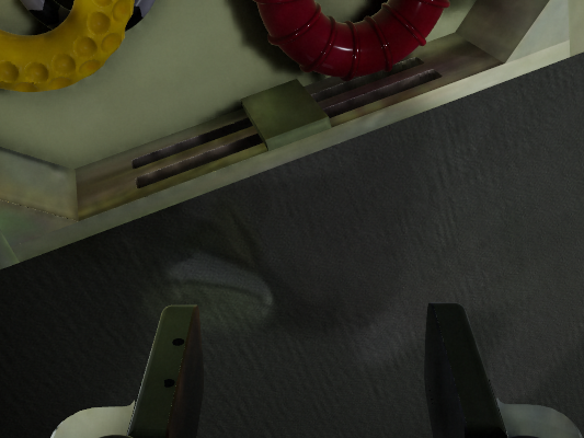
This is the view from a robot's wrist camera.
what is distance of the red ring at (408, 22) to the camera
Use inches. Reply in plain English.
From where the picture was taken, the red ring at (408, 22) is about 13.0 inches away.

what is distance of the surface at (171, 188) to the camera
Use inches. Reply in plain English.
From where the picture was taken, the surface at (171, 188) is about 12.3 inches away.

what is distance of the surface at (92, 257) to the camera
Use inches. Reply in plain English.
From where the picture was taken, the surface at (92, 257) is about 62.5 inches away.

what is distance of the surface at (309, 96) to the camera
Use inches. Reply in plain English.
From where the picture was taken, the surface at (309, 96) is about 13.2 inches away.

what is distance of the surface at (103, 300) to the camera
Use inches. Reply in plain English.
From where the picture was taken, the surface at (103, 300) is about 64.9 inches away.

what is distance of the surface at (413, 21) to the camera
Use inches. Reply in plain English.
From where the picture was taken, the surface at (413, 21) is about 13.0 inches away.

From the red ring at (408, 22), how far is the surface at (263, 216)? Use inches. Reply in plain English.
Measured point to point, the red ring at (408, 22) and the surface at (263, 216) are 52.3 inches apart.

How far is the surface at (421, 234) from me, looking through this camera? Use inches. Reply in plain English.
The range from the camera to the surface at (421, 234) is 70.9 inches.

